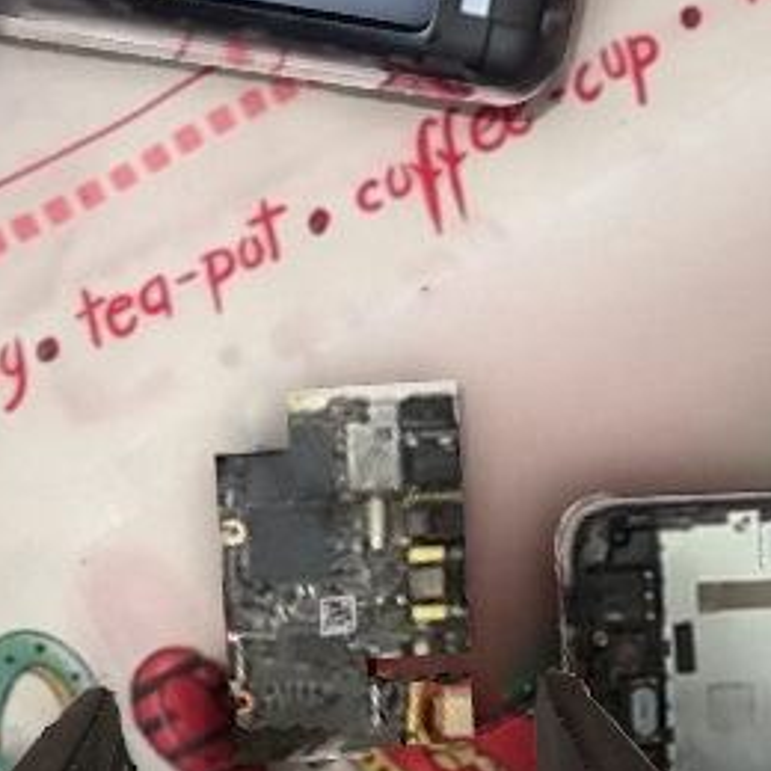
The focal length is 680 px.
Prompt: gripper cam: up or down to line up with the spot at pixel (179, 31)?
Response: up

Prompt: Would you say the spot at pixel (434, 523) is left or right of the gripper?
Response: right

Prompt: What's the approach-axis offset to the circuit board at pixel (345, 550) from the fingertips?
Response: 2.7 centimeters

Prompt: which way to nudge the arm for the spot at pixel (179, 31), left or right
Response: left

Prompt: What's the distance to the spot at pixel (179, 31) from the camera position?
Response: 11.4 centimeters

